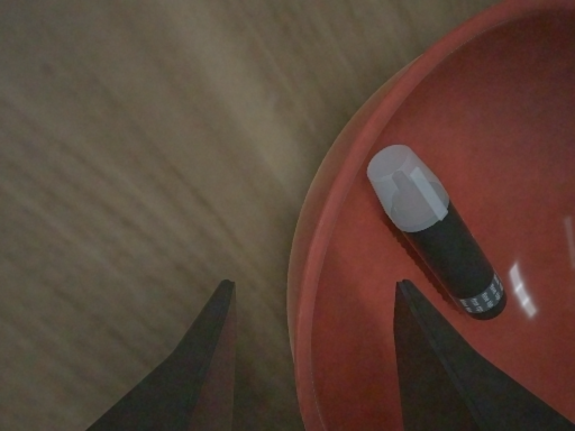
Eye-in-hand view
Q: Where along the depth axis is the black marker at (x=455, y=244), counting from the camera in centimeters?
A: 17.6
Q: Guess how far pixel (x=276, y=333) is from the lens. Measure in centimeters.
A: 18.6
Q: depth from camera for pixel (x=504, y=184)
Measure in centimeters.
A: 21.4
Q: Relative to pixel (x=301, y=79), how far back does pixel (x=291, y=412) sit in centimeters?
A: 3.4
